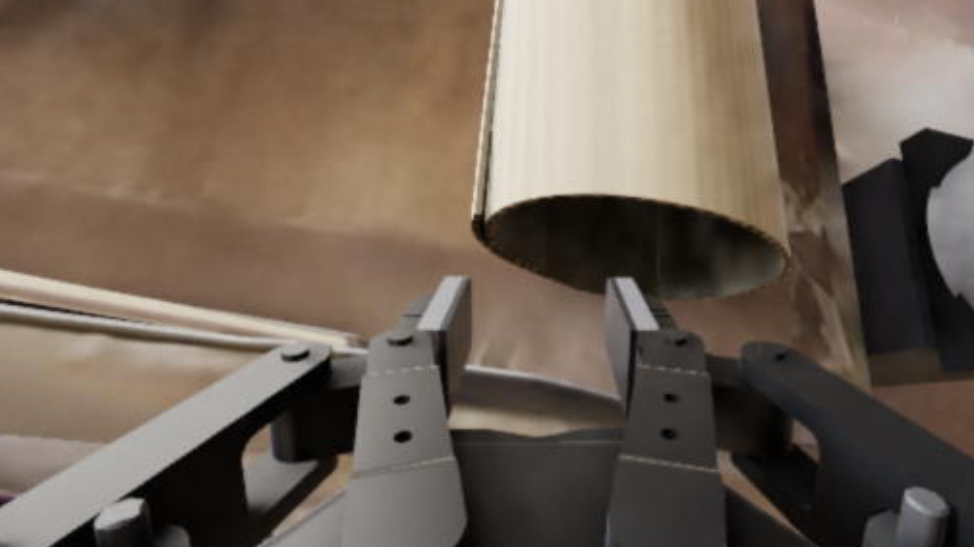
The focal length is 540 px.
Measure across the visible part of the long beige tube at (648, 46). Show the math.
Actual size ≈ 11.5 cm
Edges: (490, 46), (760, 46)
Size in the image = 760 - 490 = 270 px
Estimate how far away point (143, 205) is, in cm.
25.3
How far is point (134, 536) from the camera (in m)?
0.06
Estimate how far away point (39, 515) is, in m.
0.06
